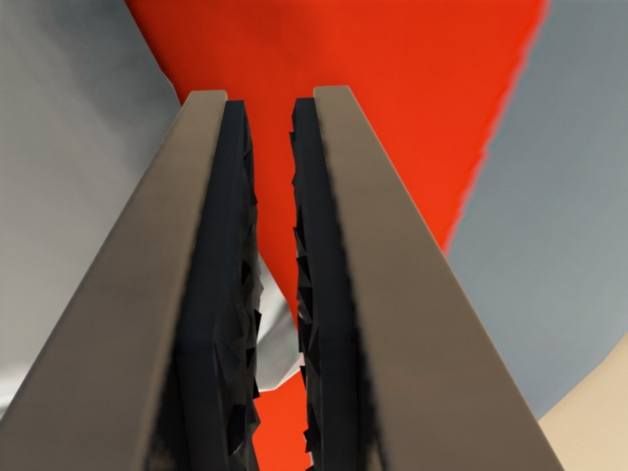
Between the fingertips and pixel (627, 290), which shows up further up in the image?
The fingertips.
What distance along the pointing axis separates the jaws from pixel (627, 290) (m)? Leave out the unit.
0.036
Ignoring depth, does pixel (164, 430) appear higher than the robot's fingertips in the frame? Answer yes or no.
No.
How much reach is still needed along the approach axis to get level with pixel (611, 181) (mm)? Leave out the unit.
33
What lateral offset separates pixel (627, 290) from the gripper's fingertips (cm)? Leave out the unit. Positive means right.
7.0
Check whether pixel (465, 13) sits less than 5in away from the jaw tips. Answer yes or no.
Yes.
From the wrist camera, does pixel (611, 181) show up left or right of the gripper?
right
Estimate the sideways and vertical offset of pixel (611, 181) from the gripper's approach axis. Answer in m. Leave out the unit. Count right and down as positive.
[0.059, 0.015]
